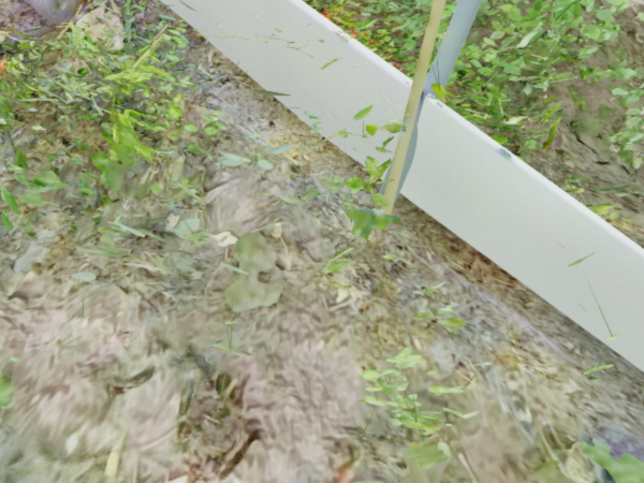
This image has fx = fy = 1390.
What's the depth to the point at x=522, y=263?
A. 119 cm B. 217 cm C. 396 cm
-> B.
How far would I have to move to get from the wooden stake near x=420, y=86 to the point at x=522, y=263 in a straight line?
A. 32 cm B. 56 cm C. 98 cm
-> A.
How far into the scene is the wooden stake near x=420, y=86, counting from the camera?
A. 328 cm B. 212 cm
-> B.
